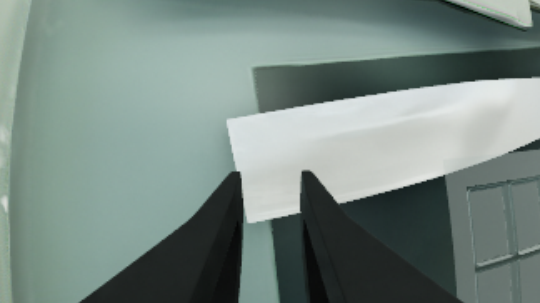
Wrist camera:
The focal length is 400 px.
Q1. The long white strip seen at (344, 149), left of the hand or right of it?
A1. right

Q2. Along the viewing direction, how far away is the long white strip seen at (344, 149)? [inches] Round it.
A2. 7 inches

Q3. What is the fingertip distance to the spot at (455, 124)? [inches] Round it.
A3. 4 inches

Q4. What's the left-right separation from the fingertips to the spot at (490, 132)? [inches] Round it.
A4. right: 5 inches

